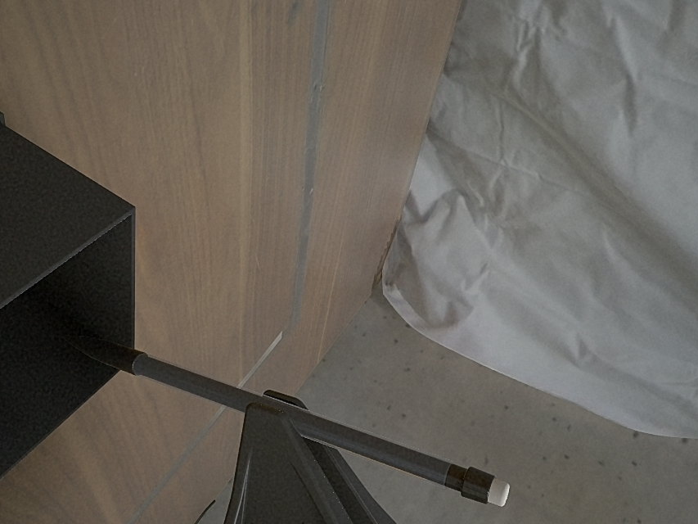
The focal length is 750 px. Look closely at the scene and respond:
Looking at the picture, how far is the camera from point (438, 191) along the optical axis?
0.969m

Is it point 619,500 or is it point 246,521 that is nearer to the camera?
point 246,521

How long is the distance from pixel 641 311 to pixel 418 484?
0.354m

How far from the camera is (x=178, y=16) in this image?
13.33 inches

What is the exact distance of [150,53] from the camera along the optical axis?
335 mm

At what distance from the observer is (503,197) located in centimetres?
88.3

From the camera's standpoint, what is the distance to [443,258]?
0.950 metres

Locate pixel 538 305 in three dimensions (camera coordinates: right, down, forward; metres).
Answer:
(0.242, 0.056, 0.950)

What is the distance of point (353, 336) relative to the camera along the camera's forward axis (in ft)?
3.514

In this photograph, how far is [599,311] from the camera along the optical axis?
3.056 ft

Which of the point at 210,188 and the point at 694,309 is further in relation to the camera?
the point at 694,309

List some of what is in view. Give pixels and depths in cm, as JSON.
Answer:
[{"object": "writing utensil", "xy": [153, 371], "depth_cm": 22.9}]

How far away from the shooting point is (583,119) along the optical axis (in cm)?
70.5

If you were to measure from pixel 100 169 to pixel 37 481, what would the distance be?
0.223 m

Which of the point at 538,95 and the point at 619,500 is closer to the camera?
the point at 538,95

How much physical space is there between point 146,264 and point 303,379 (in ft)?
1.921

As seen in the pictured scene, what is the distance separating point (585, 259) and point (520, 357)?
0.168 metres

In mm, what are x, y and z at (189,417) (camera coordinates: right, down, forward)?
(-139, 135, 655)
